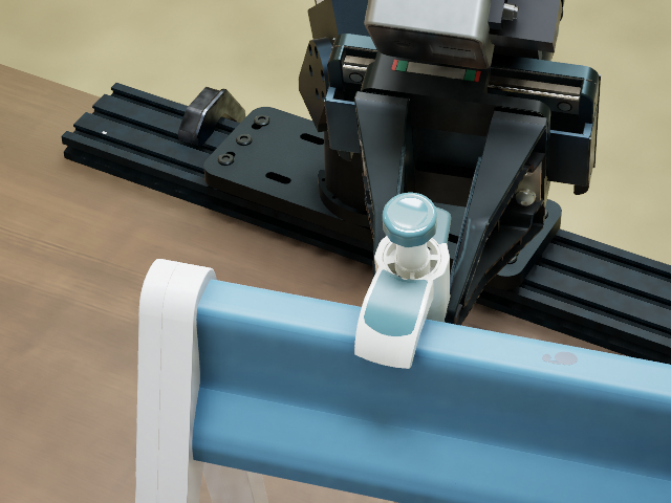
Prompt: Give me the depth of the point at 280,232. In centimetres, please. Answer in a sentence.
Response: I'd estimate 112.7 centimeters.

Prompt: How far into the scene is the point at 72,367, counting from the camera? In centimetres, please. Tell me briefly.
Response: 105.2 centimeters or so.

Prompt: How far apart, point to point, are the point at 72,367 and the point at 200,436? In centimetres, please. Tell me briefly.
Response: ~34.7 centimeters

Prompt: Tell me how far into the scene the point at 252,444 sits, measured from the camera. In centimetres, please. Answer in a sentence.
Response: It's about 71.3 centimeters away.

